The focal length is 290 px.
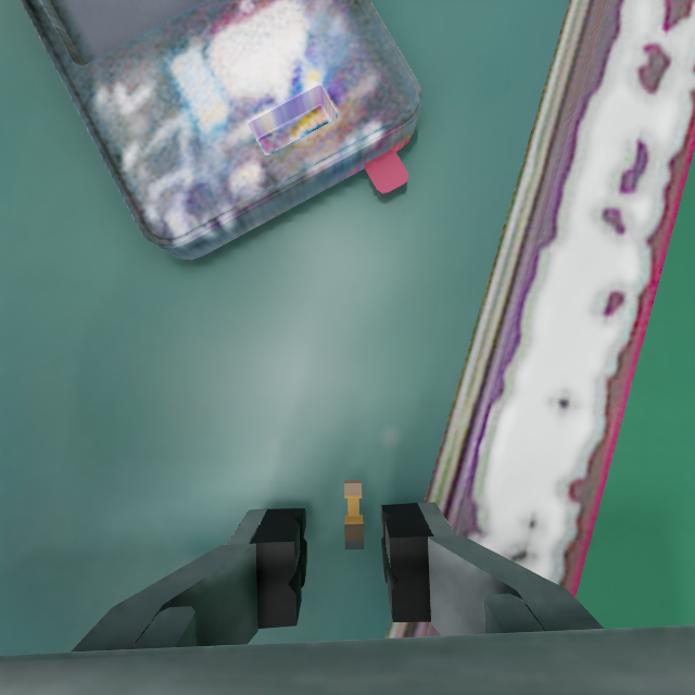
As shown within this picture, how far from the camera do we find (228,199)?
79 mm

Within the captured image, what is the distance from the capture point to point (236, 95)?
0.264ft

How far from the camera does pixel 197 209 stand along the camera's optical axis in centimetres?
7.9

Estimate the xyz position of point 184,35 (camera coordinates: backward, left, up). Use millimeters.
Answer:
(-82, 46, 87)

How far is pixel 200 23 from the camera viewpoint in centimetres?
8.2

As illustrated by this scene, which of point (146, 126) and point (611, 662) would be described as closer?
point (611, 662)

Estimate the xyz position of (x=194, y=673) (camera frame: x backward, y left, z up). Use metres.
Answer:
(-0.028, 0.015, -0.032)

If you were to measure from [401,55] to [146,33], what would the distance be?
2.82 inches

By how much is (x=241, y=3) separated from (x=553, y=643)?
0.146 m

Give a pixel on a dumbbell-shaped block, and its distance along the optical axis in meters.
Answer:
(350, 522), 0.081 meters

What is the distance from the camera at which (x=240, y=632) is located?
0.057 meters

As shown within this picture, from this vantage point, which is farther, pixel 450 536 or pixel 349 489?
pixel 349 489

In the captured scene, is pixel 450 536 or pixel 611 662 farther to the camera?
pixel 450 536

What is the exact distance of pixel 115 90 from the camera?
0.081 metres

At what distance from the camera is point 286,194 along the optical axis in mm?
81

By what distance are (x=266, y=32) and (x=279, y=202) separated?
47 mm

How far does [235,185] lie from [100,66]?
52 mm

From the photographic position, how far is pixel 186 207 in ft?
0.260
